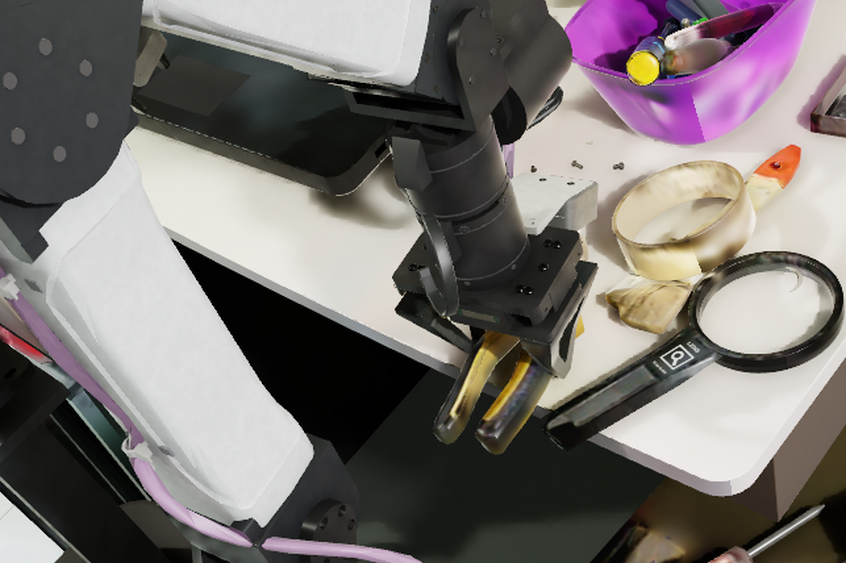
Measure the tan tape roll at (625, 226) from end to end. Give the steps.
Real span ≈ 8.8 cm
Opposite edges: (619, 246), (748, 195)
Apparent span = √((748 - 619)² + (246 - 195)²) = 139 px
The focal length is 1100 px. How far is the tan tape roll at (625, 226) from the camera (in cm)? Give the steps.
Depth = focal length × real span / apparent span = 1100 × 8.8 / 139 = 69.6 cm
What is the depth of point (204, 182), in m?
0.987
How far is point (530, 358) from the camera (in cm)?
70.3
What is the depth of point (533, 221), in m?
0.662
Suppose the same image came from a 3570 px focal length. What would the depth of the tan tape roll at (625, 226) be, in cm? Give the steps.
Depth = focal length × real span / apparent span = 3570 × 8.8 / 139 = 226.0 cm
